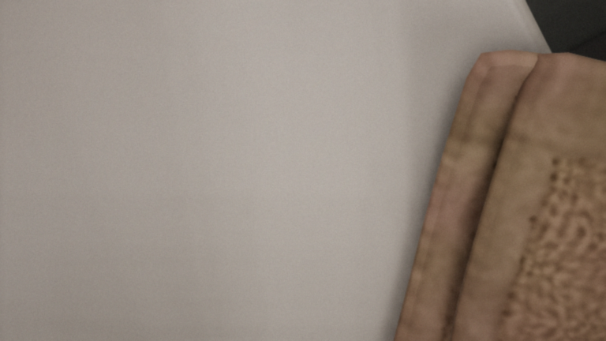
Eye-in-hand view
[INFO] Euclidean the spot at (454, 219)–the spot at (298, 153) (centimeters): 2.9
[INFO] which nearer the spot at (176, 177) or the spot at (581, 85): spot at (581, 85)
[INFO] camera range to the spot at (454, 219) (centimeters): 11.2
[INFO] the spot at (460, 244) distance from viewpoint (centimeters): 11.3
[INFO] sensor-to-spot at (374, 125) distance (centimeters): 11.7
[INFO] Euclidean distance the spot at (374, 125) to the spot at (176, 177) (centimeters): 3.6
